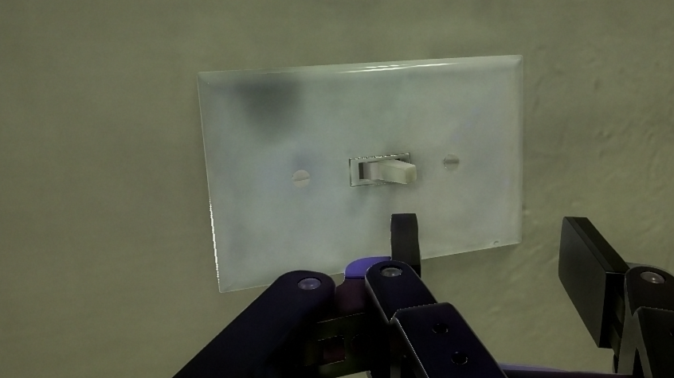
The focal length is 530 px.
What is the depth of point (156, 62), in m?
0.178
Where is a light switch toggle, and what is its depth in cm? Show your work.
Location: (403, 174)
Edges: (363, 167), (416, 173)
Apparent span = √((416 − 363)² + (173 − 167)²) = 53 px
Physical span ≈ 2.1 cm
Distance = focal length × physical span / apparent span = 530 × 2.1 / 53 = 21.0 cm
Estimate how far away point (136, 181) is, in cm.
18.2
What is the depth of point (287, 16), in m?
0.188
